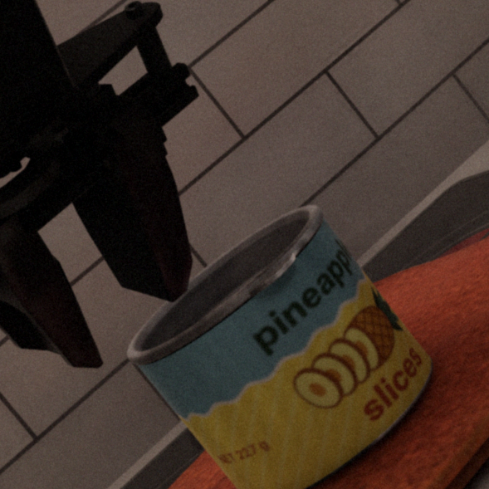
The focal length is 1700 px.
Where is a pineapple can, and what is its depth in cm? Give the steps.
Pixel: (239, 280)
Edges: (127, 356), (323, 212)
Apparent span = sqrt((323 - 127)^2 + (356 - 212)^2) = 243 px
True span ≈ 6.5 cm
Depth = focal length * true span / apparent span = 1700 * 6.5 / 243 = 45.5 cm
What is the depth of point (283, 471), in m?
0.437
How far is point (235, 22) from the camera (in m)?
0.710
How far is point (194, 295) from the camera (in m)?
0.484
